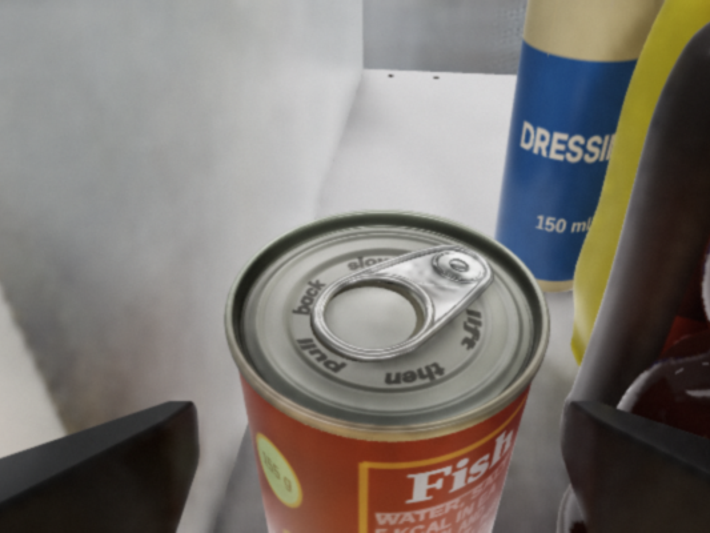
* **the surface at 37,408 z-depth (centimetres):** 9.2
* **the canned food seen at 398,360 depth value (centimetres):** 10.0
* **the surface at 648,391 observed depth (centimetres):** 10.5
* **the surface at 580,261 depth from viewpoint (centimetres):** 19.8
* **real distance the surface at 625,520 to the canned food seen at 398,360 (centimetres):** 3.9
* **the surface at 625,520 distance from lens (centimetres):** 7.6
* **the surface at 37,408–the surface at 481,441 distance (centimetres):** 6.5
